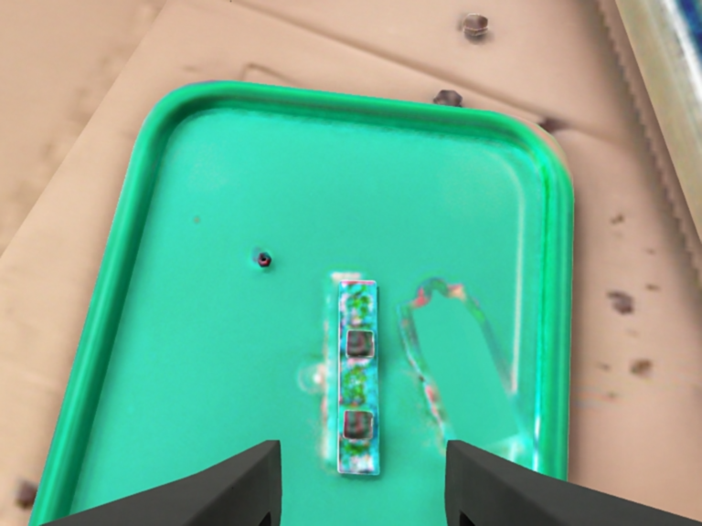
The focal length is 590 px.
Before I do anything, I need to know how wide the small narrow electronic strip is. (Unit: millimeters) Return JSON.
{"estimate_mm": 12}
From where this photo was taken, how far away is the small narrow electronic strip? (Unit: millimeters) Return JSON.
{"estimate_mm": 167}
